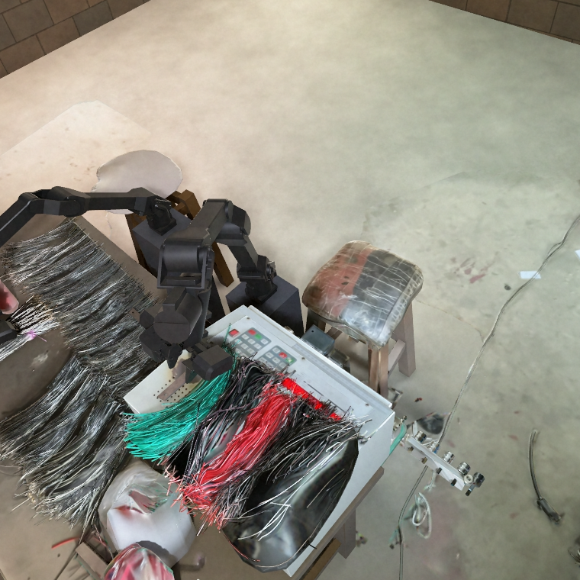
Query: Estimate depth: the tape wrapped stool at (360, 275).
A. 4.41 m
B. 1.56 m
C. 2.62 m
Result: B.
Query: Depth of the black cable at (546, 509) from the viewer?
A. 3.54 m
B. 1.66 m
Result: B.
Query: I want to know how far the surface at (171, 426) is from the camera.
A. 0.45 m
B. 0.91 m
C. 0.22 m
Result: B.
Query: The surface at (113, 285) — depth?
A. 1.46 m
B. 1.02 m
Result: A.
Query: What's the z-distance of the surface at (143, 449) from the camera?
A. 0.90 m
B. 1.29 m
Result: A.
